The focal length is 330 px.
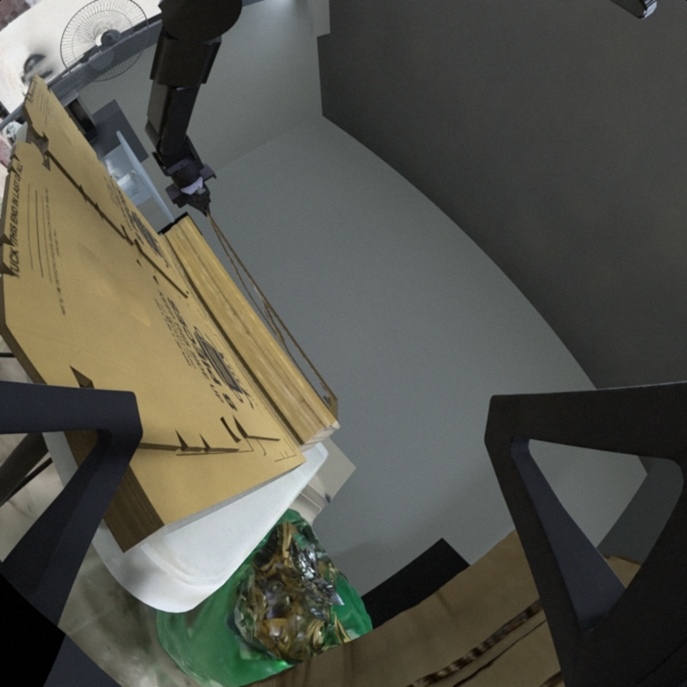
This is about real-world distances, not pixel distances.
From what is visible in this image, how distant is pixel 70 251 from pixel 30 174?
60 mm

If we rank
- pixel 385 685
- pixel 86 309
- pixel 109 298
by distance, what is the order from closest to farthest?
pixel 86 309, pixel 109 298, pixel 385 685

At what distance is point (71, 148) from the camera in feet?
0.719

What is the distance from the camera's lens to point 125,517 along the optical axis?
9.1 cm

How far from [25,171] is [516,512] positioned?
0.260 m

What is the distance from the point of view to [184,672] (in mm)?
540

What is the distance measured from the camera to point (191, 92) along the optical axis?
0.356 meters

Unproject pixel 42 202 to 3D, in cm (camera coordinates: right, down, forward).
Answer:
(-16.7, -7.8, 12.0)

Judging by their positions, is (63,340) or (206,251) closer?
(63,340)

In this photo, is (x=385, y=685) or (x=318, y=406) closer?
(x=385, y=685)

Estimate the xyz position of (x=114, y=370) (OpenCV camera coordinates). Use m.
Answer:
(-0.099, 0.012, 0.121)

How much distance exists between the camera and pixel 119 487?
0.308 feet

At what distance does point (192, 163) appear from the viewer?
0.523 meters

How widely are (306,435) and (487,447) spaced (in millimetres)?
438

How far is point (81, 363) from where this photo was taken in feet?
0.321

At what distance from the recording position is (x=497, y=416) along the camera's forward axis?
7.8 cm

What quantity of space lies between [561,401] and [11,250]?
0.571ft

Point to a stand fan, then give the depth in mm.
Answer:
[100, 60], 862 mm
